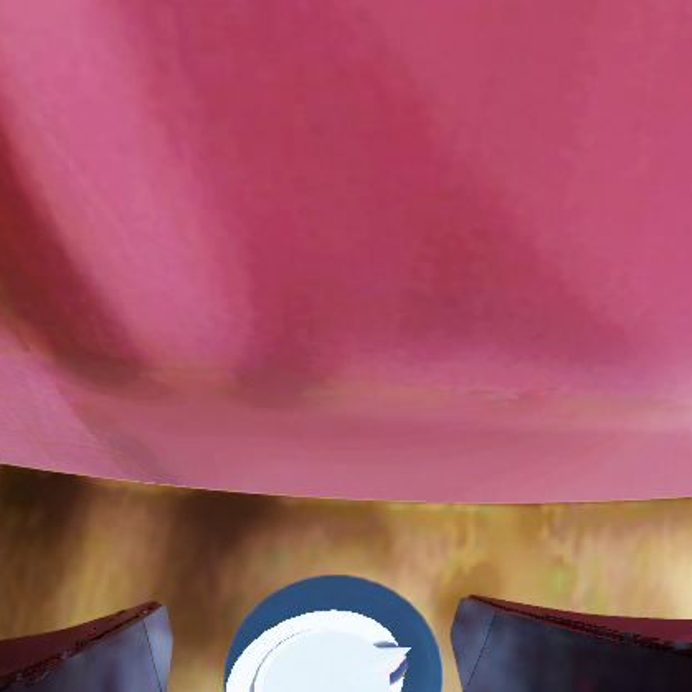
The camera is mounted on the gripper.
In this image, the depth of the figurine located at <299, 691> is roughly 7.6 cm.
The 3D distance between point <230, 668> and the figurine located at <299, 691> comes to 4.3 cm.
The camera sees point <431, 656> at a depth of 11.7 cm.
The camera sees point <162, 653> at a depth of 9.3 cm.
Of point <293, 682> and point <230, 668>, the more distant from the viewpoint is point <230, 668>.
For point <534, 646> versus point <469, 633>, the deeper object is point <469, 633>.
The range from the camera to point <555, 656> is 6.8 cm.
